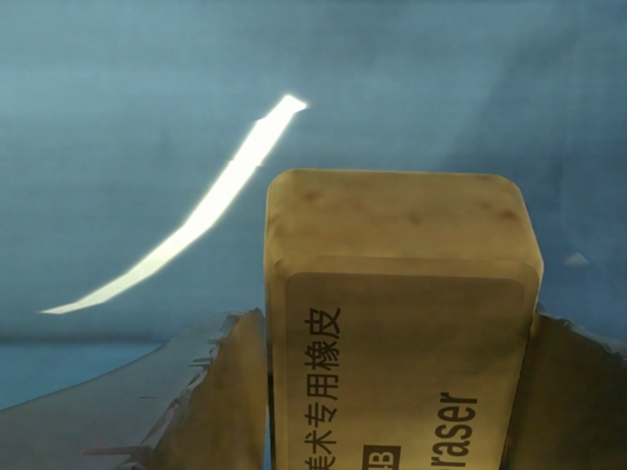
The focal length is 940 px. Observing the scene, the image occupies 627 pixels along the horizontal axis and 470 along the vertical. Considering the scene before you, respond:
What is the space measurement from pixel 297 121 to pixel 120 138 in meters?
0.03

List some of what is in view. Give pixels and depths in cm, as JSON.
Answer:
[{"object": "tan eraser", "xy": [352, 307], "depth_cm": 7.6}]

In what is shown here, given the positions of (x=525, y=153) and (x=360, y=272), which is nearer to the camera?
(x=360, y=272)

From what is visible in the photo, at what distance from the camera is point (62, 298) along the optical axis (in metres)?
0.15

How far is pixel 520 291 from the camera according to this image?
0.07 m

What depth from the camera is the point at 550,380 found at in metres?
0.07

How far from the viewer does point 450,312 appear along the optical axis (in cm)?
7.6

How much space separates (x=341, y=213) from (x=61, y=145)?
81 millimetres

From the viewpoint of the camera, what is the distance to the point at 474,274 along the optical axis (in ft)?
0.24

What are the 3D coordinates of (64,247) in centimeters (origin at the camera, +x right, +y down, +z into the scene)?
(-4.0, 0.2, 15.0)

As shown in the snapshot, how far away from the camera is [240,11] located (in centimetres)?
13.9

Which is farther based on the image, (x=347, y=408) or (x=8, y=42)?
(x=8, y=42)

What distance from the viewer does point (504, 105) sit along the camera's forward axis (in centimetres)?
14.3

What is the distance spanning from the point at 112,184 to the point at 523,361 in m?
0.08

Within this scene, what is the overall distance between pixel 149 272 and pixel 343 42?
0.157 ft

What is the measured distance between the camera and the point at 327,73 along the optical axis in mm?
141

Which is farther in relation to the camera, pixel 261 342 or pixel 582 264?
pixel 582 264

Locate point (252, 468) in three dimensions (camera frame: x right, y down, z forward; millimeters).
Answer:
(-6, 22, 88)
